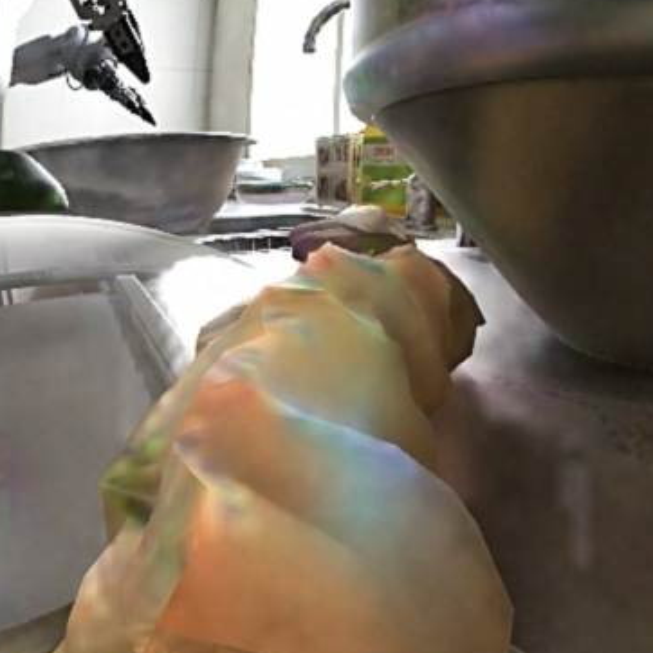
* **sensor-to-surface at x=583, y=293 distance (mm):** 134
* **the surface at x=626, y=192 camera distance (mm):** 93
* **more remote of the surface at x=87, y=80 and the surface at x=385, y=302:** surface at x=87, y=80
* **larger camera distance the surface at x=466, y=498 or the surface at x=533, y=303:** surface at x=533, y=303
* **3D dist the surface at x=87, y=80 to the surface at x=583, y=293 (mm):** 1011
* **the surface at x=419, y=392 to the surface at x=466, y=498 straight line (mm):** 26
* **distance camera to the surface at x=419, y=392 (mm):** 92
